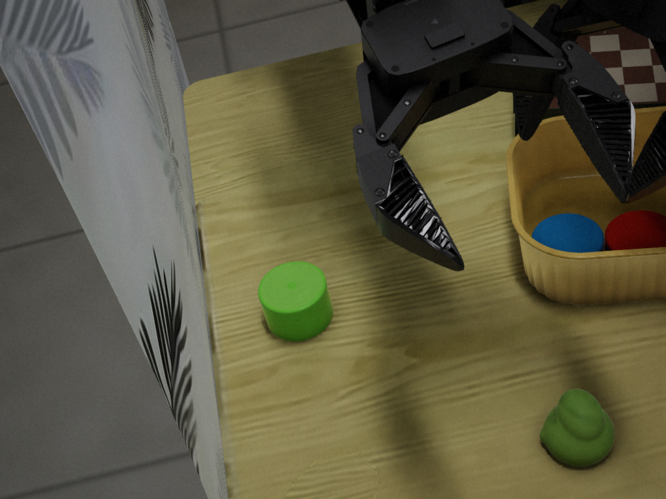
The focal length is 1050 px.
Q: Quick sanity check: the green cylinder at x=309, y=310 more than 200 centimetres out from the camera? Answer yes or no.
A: No
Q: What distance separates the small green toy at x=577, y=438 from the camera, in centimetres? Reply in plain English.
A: From the lens, the small green toy at x=577, y=438 is about 69.4 centimetres away.
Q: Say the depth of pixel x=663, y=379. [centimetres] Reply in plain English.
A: Pixel x=663, y=379 has a depth from the camera of 74.5 centimetres.
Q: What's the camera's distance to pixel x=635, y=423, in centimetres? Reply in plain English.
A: The distance from the camera to pixel x=635, y=423 is 72.3 centimetres.
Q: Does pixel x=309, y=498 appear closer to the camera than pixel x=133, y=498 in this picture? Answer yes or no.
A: Yes
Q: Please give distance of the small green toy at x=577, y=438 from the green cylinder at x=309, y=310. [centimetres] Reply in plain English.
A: Taking depth into account, the small green toy at x=577, y=438 and the green cylinder at x=309, y=310 are 22.5 centimetres apart.
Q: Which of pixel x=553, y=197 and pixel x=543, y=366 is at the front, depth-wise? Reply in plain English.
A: In the depth comparison of pixel x=553, y=197 and pixel x=543, y=366, the closer one is pixel x=543, y=366.
